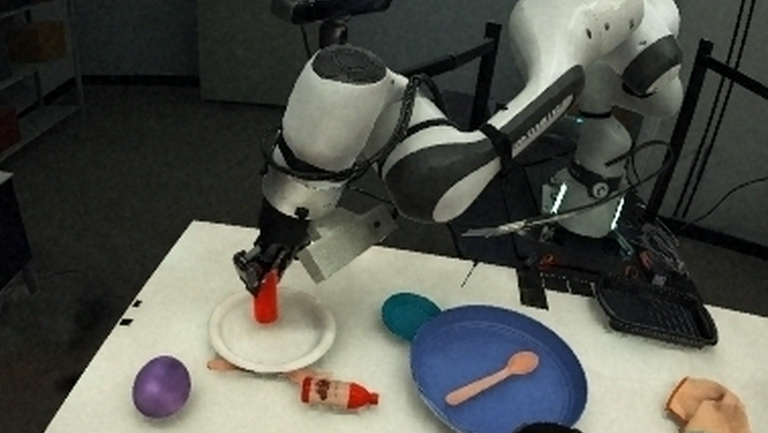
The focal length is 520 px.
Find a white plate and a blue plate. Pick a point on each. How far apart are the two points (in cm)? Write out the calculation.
White plate: at (232, 336), depth ~ 72.5 cm
Blue plate: at (482, 334), depth ~ 74.2 cm
Difference across the image ~ 36.3 cm
Depth difference = 74.2 - 72.5 = 1.7 cm
Total distance = sqrt(difference across the image**2 + depth difference**2) = sqrt(36.3**2 + 1.7**2) = 36.3 cm
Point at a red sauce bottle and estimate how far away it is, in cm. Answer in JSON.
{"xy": [261, 316], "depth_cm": 72.9}
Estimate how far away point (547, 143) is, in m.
1.521
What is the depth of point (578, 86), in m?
0.472
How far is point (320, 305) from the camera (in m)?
0.758
